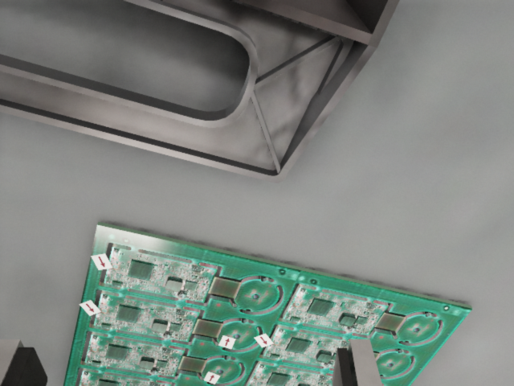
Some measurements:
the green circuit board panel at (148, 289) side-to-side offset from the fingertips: Left by 0.021 m
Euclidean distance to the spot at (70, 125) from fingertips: 0.056 m
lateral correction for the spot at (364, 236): Right
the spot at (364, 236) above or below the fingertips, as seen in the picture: Above
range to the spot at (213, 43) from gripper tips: 0.076 m
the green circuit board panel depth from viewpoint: 0.170 m
